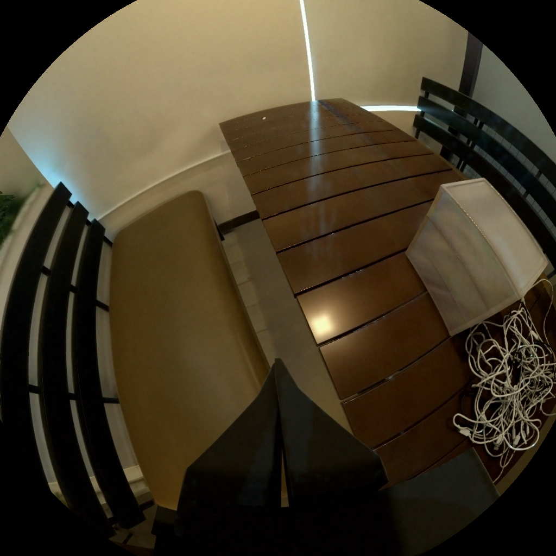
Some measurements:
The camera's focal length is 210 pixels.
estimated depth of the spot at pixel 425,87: 73 centimetres
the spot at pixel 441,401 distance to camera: 21 centimetres
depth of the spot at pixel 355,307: 30 centimetres
